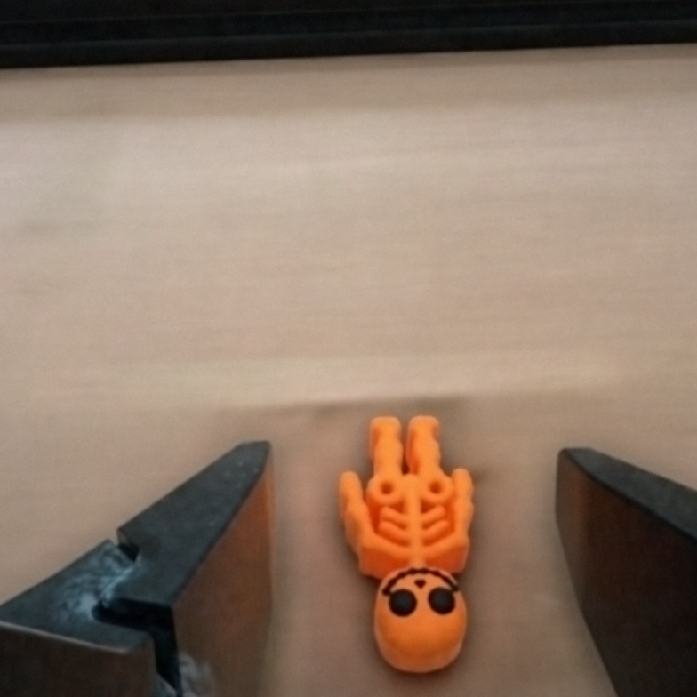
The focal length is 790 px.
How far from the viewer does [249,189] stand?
6.76 inches

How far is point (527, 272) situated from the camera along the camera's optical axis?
0.505ft

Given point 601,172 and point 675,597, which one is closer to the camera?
point 675,597

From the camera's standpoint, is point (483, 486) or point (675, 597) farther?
point (483, 486)

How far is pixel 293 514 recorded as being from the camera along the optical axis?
0.121 meters

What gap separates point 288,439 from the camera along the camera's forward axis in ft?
0.425

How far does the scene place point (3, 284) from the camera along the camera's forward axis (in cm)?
15.4

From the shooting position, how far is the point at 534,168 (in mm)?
175

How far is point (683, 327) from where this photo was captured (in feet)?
0.473

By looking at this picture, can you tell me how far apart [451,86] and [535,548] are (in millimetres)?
125

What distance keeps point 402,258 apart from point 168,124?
0.072 metres

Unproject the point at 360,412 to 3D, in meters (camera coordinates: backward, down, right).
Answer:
(-0.133, 0.011, 0.002)

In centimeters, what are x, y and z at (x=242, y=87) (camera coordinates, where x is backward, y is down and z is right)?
(-19.8, -6.6, -2.7)

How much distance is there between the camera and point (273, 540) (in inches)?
4.00

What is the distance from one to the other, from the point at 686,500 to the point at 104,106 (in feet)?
0.541

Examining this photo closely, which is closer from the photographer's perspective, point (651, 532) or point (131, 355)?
point (651, 532)

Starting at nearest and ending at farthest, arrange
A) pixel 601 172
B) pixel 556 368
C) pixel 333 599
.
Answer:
1. pixel 333 599
2. pixel 556 368
3. pixel 601 172

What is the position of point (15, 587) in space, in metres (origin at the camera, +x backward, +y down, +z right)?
(-0.114, 0.034, -0.048)

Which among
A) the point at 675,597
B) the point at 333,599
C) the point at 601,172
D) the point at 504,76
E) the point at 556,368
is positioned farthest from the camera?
the point at 504,76

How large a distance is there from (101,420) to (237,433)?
0.077ft

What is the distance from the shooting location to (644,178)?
17.3 cm

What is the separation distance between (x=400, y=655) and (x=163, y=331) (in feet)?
0.244
